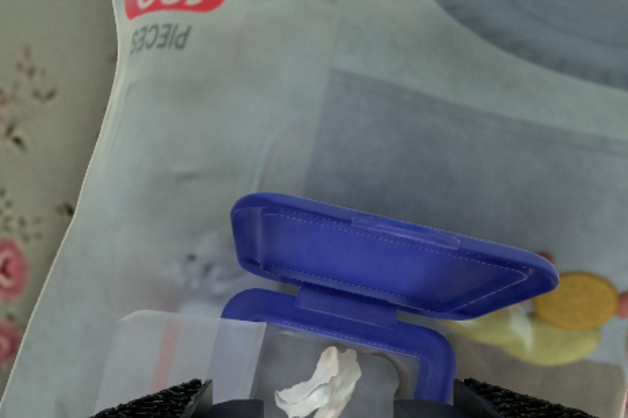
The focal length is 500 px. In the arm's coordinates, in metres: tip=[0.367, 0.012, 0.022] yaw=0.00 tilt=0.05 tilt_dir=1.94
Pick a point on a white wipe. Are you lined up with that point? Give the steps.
White wipe: at (321, 387)
Going straight down, the gripper lands at: (326, 401)
Offset right in the picture ~ -0.002 m
Offset up in the picture ~ 0.005 m
Picture right, in the arm's axes = (cos(yaw), sin(yaw)) = (cos(0.00), sin(0.00)) = (1.000, 0.000)
Picture up, in the arm's axes = (-sin(yaw), cos(yaw)) = (0.000, 1.000)
Move = offset right * picture right + offset up * picture up = -0.002 * (1.000, 0.000) + 0.005 * (0.000, 1.000) = (-0.002, 0.005) m
Target = tip + move = (0.367, 0.012) + (-0.002, 0.005) = (0.365, 0.017) m
Distance to move = sqrt((-0.002)**2 + 0.005**2) = 0.005 m
Lined up (within 0.02 m)? 0.005 < 0.02, so yes
